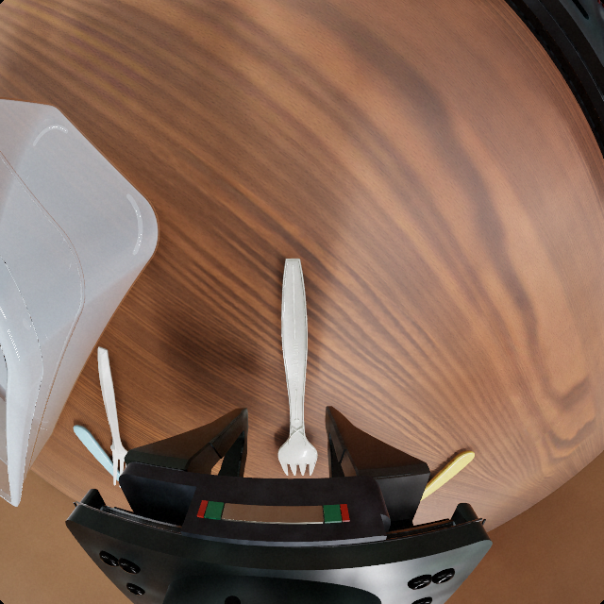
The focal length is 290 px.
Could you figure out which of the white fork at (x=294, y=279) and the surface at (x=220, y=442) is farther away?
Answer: white fork at (x=294, y=279)
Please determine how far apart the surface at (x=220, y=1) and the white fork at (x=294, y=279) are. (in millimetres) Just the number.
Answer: 139
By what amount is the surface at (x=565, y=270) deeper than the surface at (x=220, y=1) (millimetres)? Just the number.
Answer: 55
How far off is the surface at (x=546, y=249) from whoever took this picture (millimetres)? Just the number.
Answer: 126
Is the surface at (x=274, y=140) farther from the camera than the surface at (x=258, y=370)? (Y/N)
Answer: N.
